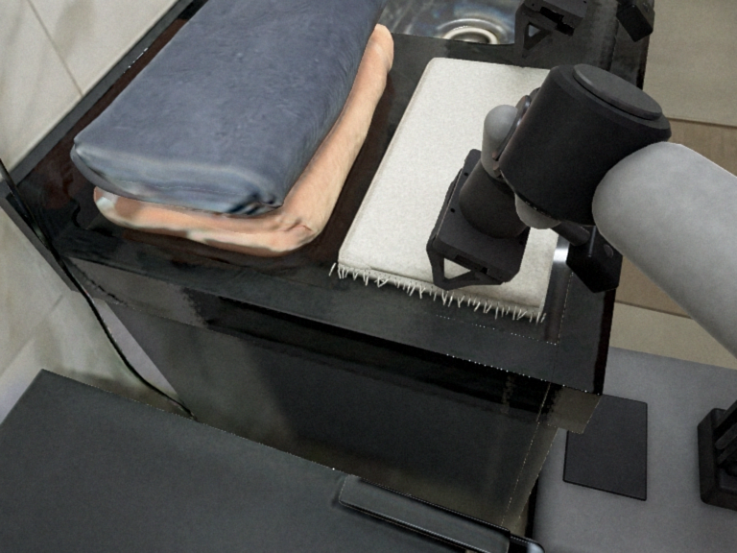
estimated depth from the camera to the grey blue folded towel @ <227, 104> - 0.541 metres.
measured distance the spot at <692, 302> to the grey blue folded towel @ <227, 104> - 0.432 metres.
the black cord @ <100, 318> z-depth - 0.683 metres.
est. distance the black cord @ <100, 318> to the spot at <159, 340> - 0.116 metres.
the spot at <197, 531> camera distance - 0.493 metres.
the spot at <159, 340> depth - 0.789 metres.
